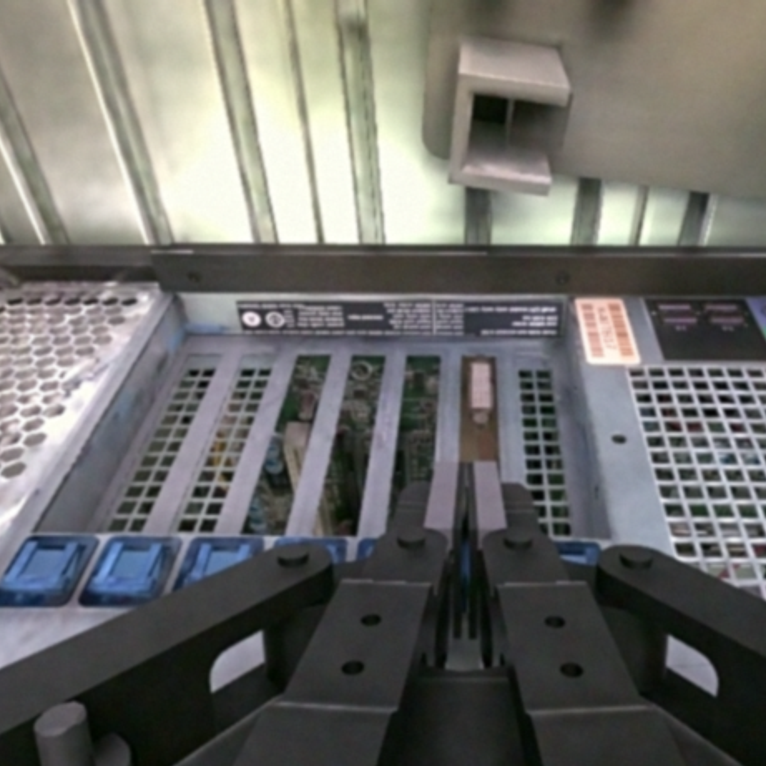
Determine if the end effector, advanced 300 mm along its pointing direction, would still be short of point <507, 354>.
Answer:
No
Compute the displacement from the fingertips to point <698, 15> in the end-effector frame. Give it in millimetres. Just the number. Positive means right and up and forward.
Answer:
68, 119, 86
Sideways adjustment for point <341, 459>? Give it in millimetres. Just the number. Use signs: + is right.
Answer:
-55
to point at point <507, 354> how must the gripper move in left right and up down
Give it in millimetres. Just the number. Positive means right and up.
Answer:
15, 12
How far forward is point <341, 459>, measured from the fingertips along where the gripper points? Give it in millimetres. Just the number.
Answer:
144
